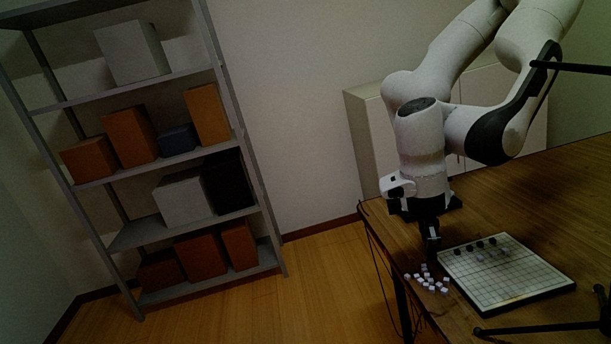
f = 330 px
Tell me how far into the scene point (243,21) sits, measured from the camera.
[A] 3.50 m
[B] 1.84 m
[B]
If I'm looking through this camera, how far away is point (253,172)?
[A] 4.87 m
[B] 2.92 m
[C] 8.14 m
[D] 1.74 m
[D]
Say the depth of point (546,239).
[A] 1.64 m
[B] 0.75 m
[B]
Where along the depth axis is point (480,90), counting from the camera?
[A] 1.70 m
[B] 2.95 m
[A]
Range to point (339,190)?
[A] 4.70 m
[B] 9.64 m
[C] 2.30 m
[C]
How far into the scene is point (299,88), counting from the camera?
[A] 1.33 m
[B] 2.01 m
[C] 3.05 m
[B]
How far does point (269,113) lie from the point of view of this shot?
[A] 3.14 m
[B] 4.85 m
[C] 2.04 m
[D] 1.32 m
[C]
In three-dimensional space, how far apart are point (243,21) and point (299,88)?
[A] 0.28 m
[B] 0.49 m
[B]
